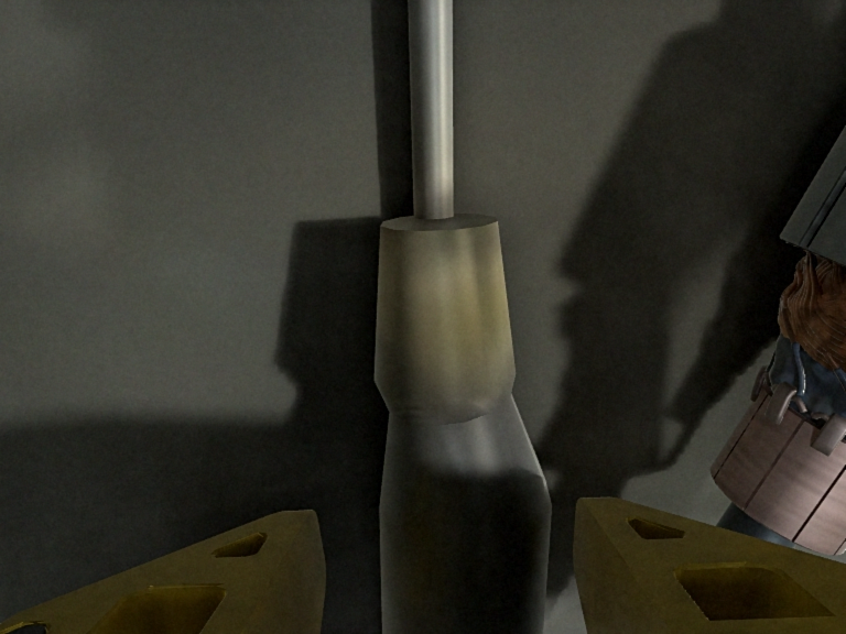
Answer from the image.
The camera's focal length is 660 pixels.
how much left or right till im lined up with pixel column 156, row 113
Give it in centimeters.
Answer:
Roughly 3.8 cm to the left.
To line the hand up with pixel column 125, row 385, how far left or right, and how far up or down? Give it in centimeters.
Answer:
4.8 cm to the left and 1.6 cm up in the end effector's frame.
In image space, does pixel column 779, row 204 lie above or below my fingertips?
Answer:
In the shot, pixel column 779, row 204 is above the fingertips.
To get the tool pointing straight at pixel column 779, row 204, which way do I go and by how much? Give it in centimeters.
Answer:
You'd go 5.1 cm to the right and 3.9 cm up.
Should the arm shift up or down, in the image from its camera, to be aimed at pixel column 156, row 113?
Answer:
Go up to aim at pixel column 156, row 113.
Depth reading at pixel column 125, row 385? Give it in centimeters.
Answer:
9.8 cm or so.
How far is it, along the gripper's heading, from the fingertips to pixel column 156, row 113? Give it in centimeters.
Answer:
Approximately 1.9 cm.
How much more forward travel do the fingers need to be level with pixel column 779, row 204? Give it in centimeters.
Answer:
2.9 cm forward.
